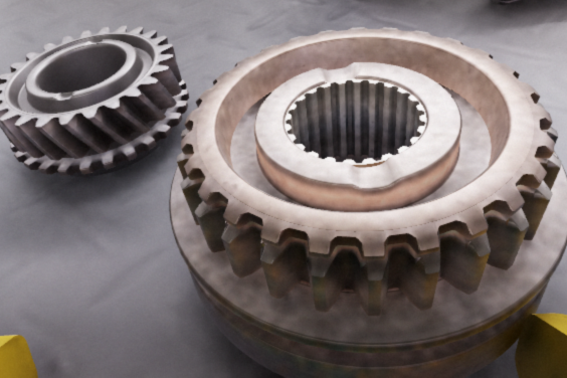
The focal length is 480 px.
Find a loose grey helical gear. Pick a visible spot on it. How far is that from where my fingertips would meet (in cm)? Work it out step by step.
Where the fingertips would meet: pixel (272, 346), depth ≈ 9.3 cm
Loose grey helical gear: pixel (133, 80), depth ≈ 16.8 cm
Ahead = object depth − fingertip depth = 16.8 − 9.3 = 7.5 cm
Right of the fingertips ≈ -4.6 cm
Down from the fingertips ≈ -6.4 cm
Total distance = √(ahead² + right² + down²) = √(7.5² + (-4.6)² + (-6.4)²) = 10.9 cm
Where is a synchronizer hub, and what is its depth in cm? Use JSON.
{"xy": [430, 162], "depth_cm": 8.4}
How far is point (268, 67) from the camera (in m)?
0.115
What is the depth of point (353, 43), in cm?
11.7
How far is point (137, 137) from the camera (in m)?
0.168
